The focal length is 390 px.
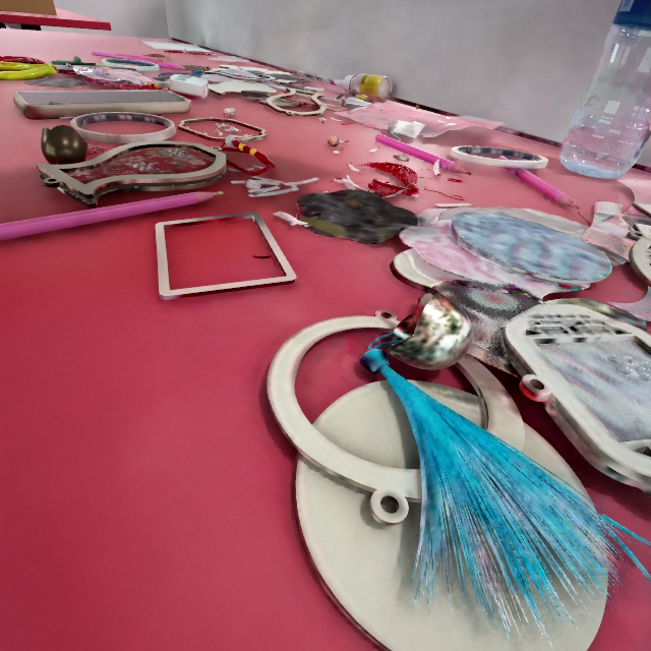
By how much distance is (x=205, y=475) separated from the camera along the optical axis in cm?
10.6

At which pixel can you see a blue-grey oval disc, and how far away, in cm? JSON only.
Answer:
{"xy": [525, 246], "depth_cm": 21.8}

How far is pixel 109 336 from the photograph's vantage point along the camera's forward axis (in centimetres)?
14.6

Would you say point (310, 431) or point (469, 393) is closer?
point (310, 431)

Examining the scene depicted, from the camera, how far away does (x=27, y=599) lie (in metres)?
0.08

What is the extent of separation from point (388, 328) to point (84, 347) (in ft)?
0.37

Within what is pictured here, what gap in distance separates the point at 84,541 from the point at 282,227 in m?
0.18

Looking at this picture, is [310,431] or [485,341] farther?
[485,341]

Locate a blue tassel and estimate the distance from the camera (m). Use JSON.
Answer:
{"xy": [439, 431], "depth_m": 0.112}

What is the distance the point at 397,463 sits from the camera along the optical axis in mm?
111

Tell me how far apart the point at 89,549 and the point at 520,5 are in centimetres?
64.6

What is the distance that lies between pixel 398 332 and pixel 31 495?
12.1cm

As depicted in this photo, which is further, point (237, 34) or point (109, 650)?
point (237, 34)

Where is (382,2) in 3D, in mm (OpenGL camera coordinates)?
(90, 508, -617)

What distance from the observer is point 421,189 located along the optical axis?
313 millimetres

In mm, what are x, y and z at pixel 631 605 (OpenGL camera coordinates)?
(71, -65, -91)

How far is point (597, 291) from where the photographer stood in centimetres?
20.8

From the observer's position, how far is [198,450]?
112mm

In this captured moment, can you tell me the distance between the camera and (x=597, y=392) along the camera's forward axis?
0.13 meters
